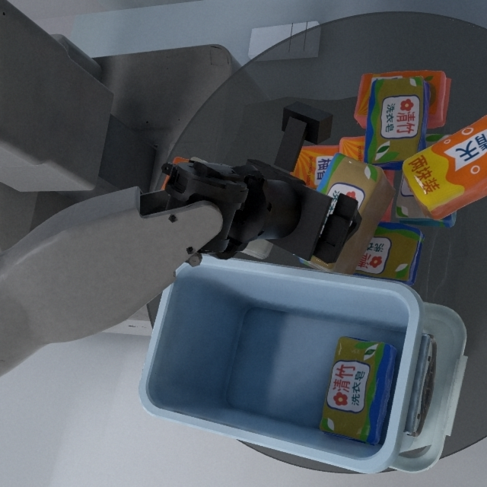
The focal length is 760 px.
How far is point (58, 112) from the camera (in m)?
1.067
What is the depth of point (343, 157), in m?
0.863
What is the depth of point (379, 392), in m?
0.838
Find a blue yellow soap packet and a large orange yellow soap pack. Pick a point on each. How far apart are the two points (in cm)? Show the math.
Blue yellow soap packet: at (360, 399), depth ~ 84.3 cm
Large orange yellow soap pack: at (457, 160), depth ~ 81.2 cm
Difference in the image plane ~ 28.0 cm
Depth difference = 84.3 - 81.2 = 3.1 cm
Straight-line distance = sqrt(difference in the image plane**2 + depth difference**2) = sqrt(28.0**2 + 3.1**2) = 28.2 cm
